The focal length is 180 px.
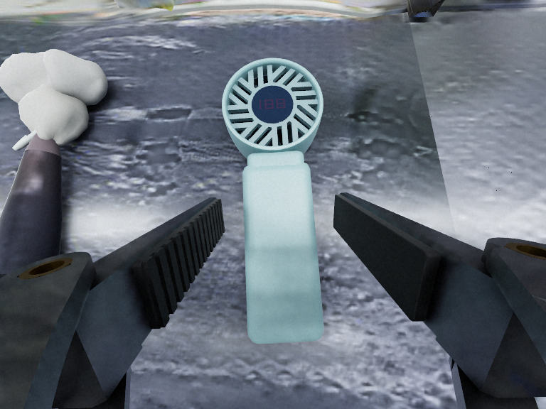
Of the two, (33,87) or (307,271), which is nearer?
(307,271)

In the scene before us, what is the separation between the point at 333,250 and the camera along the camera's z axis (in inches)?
4.99

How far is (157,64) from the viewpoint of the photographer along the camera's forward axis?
163 mm

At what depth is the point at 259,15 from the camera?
17.3cm

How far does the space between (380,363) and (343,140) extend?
0.158 metres

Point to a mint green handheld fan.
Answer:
(276,224)

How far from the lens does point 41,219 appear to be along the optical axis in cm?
11.6

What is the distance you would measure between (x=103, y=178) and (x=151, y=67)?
0.361 feet

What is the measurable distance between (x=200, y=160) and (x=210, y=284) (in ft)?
0.310

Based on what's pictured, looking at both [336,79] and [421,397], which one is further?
[336,79]

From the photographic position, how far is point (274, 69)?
0.404ft

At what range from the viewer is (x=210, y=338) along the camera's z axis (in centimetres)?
11.7

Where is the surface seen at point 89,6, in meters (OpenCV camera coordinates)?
(-0.179, -0.193, 0.172)

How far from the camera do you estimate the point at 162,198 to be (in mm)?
137

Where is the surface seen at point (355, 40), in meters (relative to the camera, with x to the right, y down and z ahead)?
(0.077, -0.154, 0.165)

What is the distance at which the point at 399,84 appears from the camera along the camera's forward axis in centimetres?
15.4

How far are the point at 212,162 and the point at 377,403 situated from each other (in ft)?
0.641

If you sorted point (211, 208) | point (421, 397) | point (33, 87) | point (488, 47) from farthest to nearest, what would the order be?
point (488, 47) > point (33, 87) > point (421, 397) > point (211, 208)
